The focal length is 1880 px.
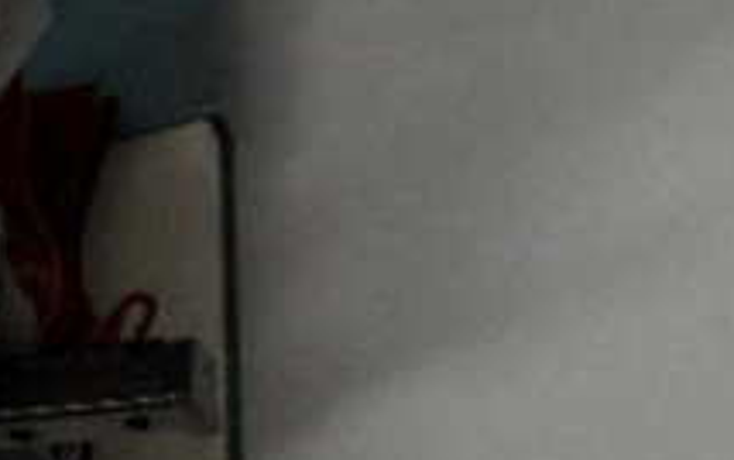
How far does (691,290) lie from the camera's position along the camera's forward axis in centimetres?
42.2

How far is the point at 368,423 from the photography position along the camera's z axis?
0.42 m

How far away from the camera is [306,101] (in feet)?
1.63

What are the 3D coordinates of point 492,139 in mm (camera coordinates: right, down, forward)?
(31, -23, 470)

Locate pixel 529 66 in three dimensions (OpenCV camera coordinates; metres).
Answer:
(0.042, -0.042, 0.484)

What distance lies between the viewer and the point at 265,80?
507 millimetres

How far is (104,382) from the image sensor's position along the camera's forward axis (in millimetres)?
309

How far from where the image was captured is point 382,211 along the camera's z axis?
0.46 m

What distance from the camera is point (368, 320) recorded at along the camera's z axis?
442 mm

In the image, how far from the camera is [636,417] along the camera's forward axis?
403 millimetres

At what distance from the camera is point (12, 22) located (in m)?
0.35
